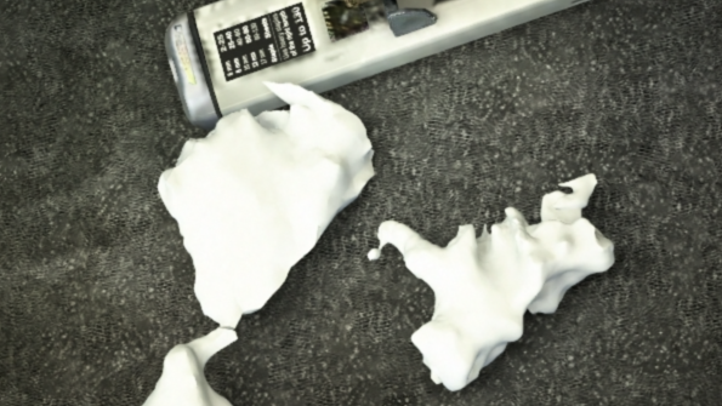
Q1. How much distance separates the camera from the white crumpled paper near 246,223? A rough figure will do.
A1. about 1.9 metres

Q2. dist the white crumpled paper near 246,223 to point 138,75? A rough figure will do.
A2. about 0.2 metres

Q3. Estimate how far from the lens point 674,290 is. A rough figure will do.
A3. about 1.9 metres

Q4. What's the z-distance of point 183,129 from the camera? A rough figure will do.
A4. about 2.0 metres

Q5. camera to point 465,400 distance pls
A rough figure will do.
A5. about 1.9 metres

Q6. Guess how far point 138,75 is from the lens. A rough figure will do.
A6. about 2.1 metres

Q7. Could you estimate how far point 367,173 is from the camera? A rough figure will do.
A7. about 2.0 metres

